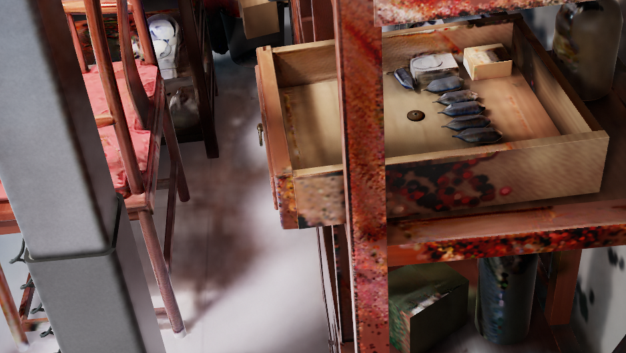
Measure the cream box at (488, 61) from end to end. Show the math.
True size ≈ 5.5 cm
Endpoints: (463, 65), (511, 58)
Size in the image = √((511 - 463)² + (65 - 58)²) = 49 px
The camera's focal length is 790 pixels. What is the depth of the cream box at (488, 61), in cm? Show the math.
Distance = focal length · true size / size in the image = 790 · 5.5 / 49 = 88.7 cm
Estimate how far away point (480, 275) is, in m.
1.166
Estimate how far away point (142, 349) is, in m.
1.467
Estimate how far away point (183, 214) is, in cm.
244.9
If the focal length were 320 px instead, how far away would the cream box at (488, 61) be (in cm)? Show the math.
Distance = focal length · true size / size in the image = 320 · 5.5 / 49 = 35.9 cm
